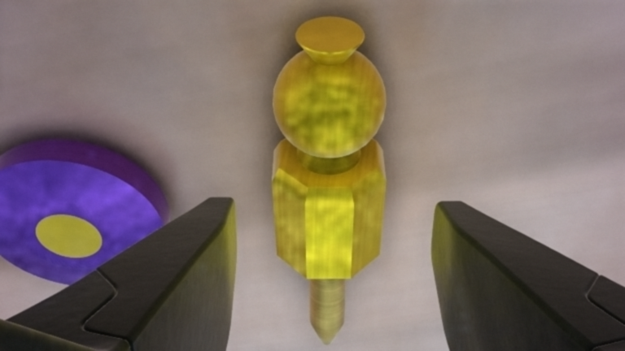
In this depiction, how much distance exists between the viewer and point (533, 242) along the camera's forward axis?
0.09 m

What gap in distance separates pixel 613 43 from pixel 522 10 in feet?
0.06

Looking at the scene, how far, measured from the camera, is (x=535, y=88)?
126 millimetres

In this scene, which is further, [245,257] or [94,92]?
[245,257]

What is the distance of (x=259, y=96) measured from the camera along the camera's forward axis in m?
0.13

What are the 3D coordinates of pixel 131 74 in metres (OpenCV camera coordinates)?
(-0.033, -0.018, 0.124)

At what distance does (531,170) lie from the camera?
14.0 centimetres

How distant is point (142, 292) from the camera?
0.238 feet

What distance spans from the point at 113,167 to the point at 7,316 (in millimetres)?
70

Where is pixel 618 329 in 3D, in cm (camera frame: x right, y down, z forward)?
(2.9, 1.5, 6.5)

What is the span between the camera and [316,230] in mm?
122

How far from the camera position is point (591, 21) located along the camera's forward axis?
0.383 ft

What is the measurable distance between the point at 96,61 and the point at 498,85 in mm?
73

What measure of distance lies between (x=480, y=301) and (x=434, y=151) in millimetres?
53

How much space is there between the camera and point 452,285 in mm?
99

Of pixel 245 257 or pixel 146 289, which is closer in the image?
pixel 146 289

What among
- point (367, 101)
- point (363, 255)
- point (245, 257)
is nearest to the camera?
point (367, 101)

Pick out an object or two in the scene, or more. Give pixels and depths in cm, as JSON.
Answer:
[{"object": "yellow peg", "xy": [342, 162], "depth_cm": 11.9}]
